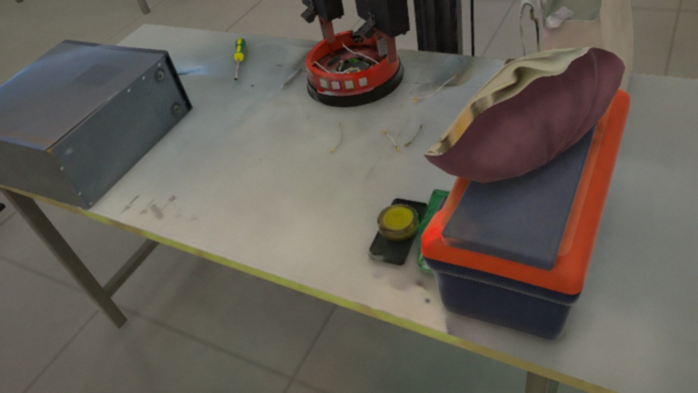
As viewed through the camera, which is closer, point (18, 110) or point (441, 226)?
point (441, 226)

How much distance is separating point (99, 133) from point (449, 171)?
78.3cm

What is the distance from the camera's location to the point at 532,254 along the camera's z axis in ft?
2.17

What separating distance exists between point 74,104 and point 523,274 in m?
0.98

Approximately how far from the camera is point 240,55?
1.51 meters

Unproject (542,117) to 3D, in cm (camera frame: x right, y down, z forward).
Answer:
(24.5, -10.0, 70.5)

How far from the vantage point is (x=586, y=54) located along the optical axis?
75.3 cm

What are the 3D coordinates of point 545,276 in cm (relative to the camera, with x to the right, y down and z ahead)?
(23.7, 9.6, 66.9)

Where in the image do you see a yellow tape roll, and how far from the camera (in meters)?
(393, 222), 0.951 meters

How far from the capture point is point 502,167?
69.9 centimetres

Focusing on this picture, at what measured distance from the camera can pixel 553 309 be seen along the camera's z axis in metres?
0.72

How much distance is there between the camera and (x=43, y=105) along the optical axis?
1199 millimetres

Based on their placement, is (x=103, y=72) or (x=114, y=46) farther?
(x=114, y=46)

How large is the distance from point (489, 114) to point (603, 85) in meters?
0.18

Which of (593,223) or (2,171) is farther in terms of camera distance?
(2,171)

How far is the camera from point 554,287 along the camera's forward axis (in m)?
0.67

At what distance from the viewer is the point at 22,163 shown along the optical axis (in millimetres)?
1153

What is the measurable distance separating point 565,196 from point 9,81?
1.26 metres

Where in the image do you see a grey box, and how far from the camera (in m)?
(78, 158), 1.124 m
